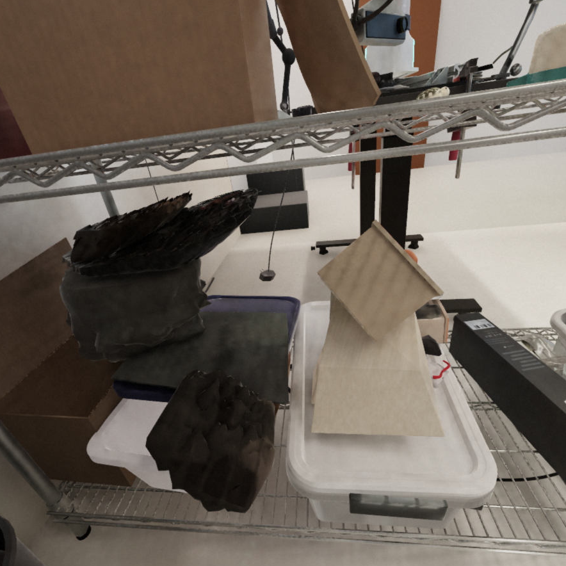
Pixel x=234, y=317 lies at roughly 687 mm from the camera.
From the camera's viewpoint, the farther of the dark faceted block located at x=199, y=436 and the dark jagged slab located at x=152, y=216 is the dark jagged slab.
From the look of it, pixel x=524, y=107 is 642 mm from the camera.
The offset in depth of the long black box located at x=547, y=419 relative to pixel x=347, y=159 is 305 mm.
From where the picture was taken, pixel x=376, y=399 is about 403 mm away.
Between pixel x=130, y=214 and pixel x=502, y=73, the lens is nearest to pixel x=130, y=214.
Going straight from the dark faceted block located at x=199, y=436 to the long black box located at x=547, y=419 covers 598 mm.
